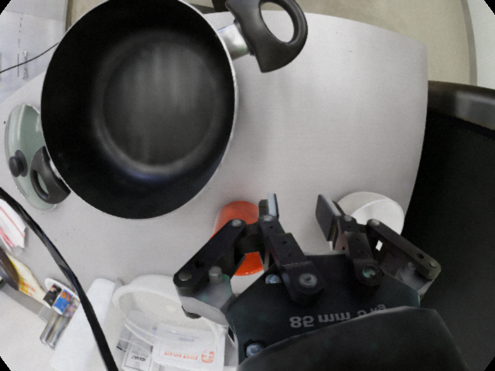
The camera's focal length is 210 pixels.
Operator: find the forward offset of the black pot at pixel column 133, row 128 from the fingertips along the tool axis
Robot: 11.6 cm
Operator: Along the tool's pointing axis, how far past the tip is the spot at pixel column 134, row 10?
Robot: 5.5 cm
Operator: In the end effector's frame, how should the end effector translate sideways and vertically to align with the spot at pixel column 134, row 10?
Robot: left 17.0 cm, then up 20.3 cm
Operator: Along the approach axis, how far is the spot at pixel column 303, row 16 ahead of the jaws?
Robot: 1.9 cm
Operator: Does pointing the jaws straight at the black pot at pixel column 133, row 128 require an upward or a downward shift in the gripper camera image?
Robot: up
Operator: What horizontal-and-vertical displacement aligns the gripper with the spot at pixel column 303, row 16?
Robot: right 0.4 cm, then up 15.7 cm
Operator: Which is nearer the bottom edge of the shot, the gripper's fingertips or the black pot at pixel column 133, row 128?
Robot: the gripper's fingertips
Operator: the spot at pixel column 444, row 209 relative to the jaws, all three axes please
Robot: right 36.3 cm, then down 7.9 cm, then forward 12.1 cm
